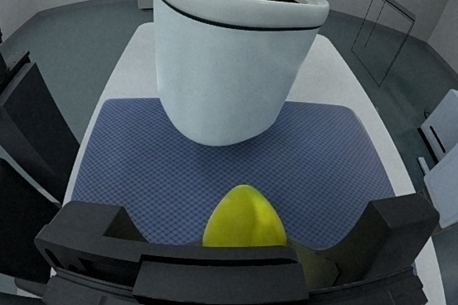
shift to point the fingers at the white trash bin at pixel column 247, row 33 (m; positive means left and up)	0.00, 0.13
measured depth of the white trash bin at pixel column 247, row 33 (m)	0.12
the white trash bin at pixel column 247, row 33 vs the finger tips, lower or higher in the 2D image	higher
